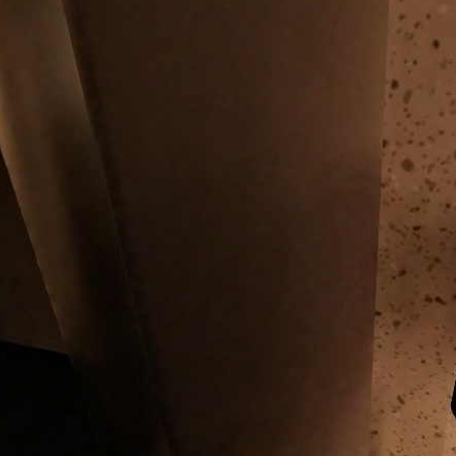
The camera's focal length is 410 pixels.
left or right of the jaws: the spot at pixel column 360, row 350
right
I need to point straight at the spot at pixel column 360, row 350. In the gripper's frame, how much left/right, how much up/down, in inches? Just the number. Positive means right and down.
(1.3, 1.6)
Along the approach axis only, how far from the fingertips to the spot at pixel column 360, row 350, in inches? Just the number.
2.8
